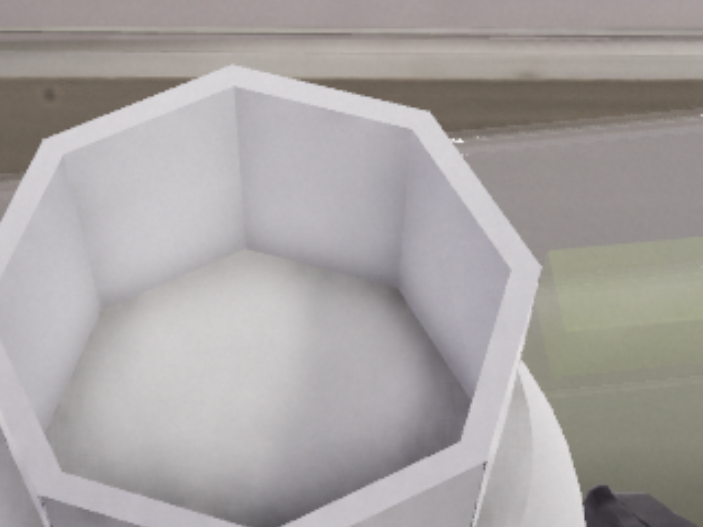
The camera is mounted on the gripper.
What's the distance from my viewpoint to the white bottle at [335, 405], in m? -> 0.088
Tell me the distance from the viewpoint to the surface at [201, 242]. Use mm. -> 91
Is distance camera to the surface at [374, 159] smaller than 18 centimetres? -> yes
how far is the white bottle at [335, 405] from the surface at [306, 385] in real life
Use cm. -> 0.2
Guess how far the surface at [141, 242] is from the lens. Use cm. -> 8.8
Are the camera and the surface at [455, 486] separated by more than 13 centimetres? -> no
